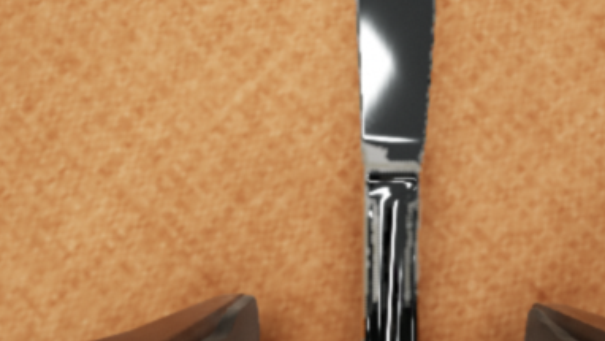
[request] How far into the scene is the spot at (602, 265), counting from the camera?
A: 1.9 in
B: 3.1 in
C: 9.0 in
D: 5.3 in
[reply] D: 5.3 in
[request] How far into the scene is the spot at (304, 10), counting from the camera?
A: 21.3 in
B: 11.1 in
C: 3.0 in
D: 5.8 in
[reply] D: 5.8 in
[request] Depth reading at the spot at (8, 195)?
A: 2.2 in
B: 5.7 in
C: 3.5 in
D: 1.3 in
[reply] B: 5.7 in
[request] I want to know how far the spot at (352, 199) is from the camera.
A: 3.7 in
B: 5.5 in
C: 2.4 in
D: 1.6 in
[reply] B: 5.5 in
[request] How much is the distance from the spot at (304, 10) to the spot at (352, 199)?
A: 4.1 in
B: 2.5 in
C: 6.7 in
D: 1.6 in
[reply] D: 1.6 in
[request] Find the depth of the spot at (265, 281).
A: 5.4 in
B: 11.8 in
[reply] A: 5.4 in
[request] How far does the spot at (8, 195) sit from the spot at (265, 281)?
A: 2.0 in
B: 8.3 in
C: 5.2 in
D: 3.3 in
[reply] A: 2.0 in
[request] 3.7 in: is the spot at (555, 7) farther than that from the camera?
A: Yes
B: No
[reply] A: Yes
